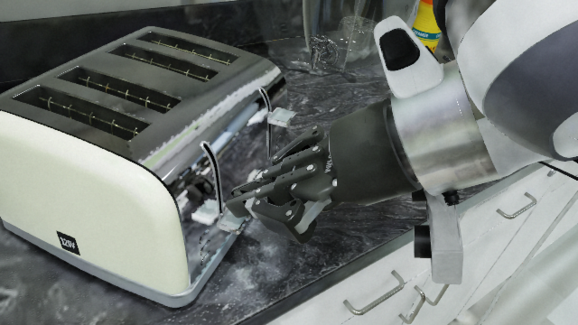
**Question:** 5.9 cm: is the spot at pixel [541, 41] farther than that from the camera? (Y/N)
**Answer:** Y

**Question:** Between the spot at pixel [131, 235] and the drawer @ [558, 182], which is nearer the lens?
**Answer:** spot at pixel [131, 235]

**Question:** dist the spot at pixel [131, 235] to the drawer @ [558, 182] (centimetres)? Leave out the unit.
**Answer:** 98.9

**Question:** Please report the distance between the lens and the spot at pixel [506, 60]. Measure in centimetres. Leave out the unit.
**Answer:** 15.3

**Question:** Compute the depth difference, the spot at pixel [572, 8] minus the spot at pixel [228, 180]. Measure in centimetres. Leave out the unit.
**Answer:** -26.5

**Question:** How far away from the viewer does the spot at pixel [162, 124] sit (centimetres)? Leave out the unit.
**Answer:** 35.3

